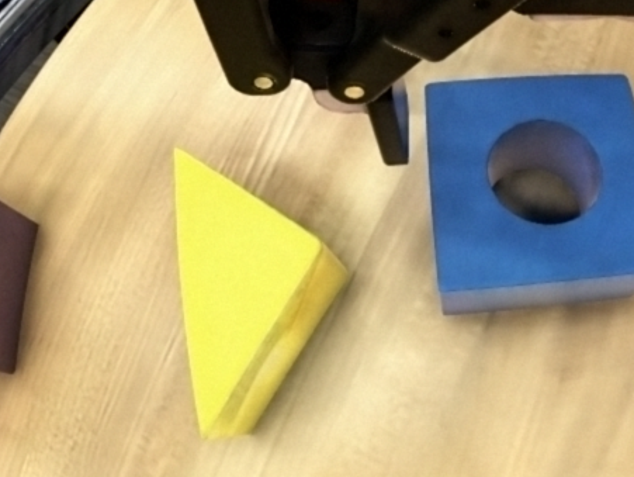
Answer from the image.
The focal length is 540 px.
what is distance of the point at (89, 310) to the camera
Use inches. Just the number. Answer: 9.1
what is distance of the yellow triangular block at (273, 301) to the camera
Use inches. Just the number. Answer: 6.6
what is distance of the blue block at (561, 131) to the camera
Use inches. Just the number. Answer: 6.6
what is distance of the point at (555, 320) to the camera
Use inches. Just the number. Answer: 7.1
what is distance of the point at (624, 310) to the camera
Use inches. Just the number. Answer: 6.9
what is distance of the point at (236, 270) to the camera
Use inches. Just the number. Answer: 6.9
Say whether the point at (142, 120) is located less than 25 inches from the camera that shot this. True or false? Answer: True.
